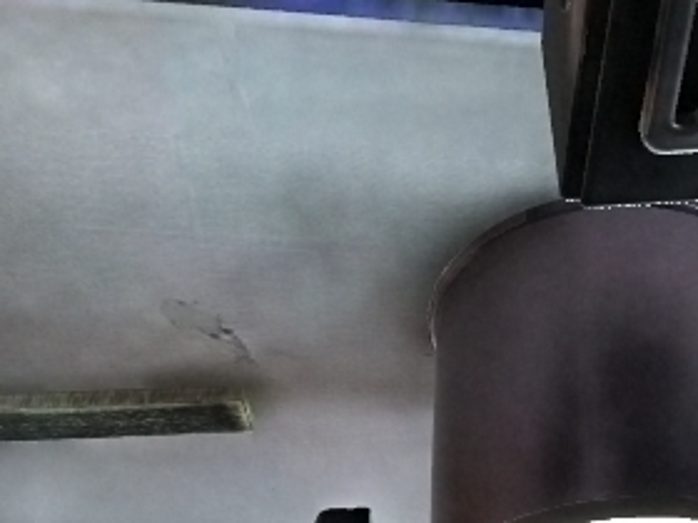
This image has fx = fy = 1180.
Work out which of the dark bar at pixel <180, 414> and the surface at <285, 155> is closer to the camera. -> Closer: the surface at <285, 155>
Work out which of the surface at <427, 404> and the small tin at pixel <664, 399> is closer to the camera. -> Closer: the small tin at pixel <664, 399>
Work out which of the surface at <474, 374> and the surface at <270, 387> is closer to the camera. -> Closer: the surface at <474, 374>
